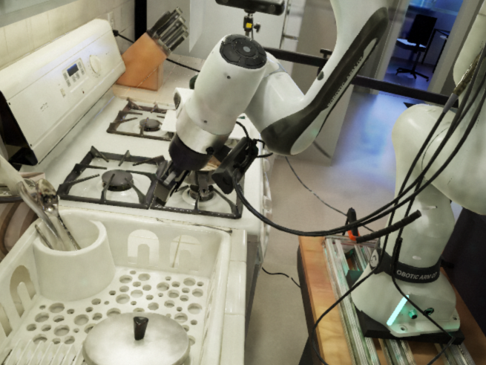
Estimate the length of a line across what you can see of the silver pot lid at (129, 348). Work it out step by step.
Physical span ~ 15.3 cm
Opposite edges: (82, 348), (190, 348)
Span in the image = 190 - 82 = 108 px
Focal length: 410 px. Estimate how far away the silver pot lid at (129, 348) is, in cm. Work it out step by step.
Depth = focal length * physical span / span in the image = 410 * 15.3 / 108 = 58.1 cm
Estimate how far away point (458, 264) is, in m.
1.018
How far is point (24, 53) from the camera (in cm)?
105.0
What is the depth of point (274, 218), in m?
2.744
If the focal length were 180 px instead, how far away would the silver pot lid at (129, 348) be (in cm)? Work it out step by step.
Depth = focal length * physical span / span in the image = 180 * 15.3 / 108 = 25.5 cm
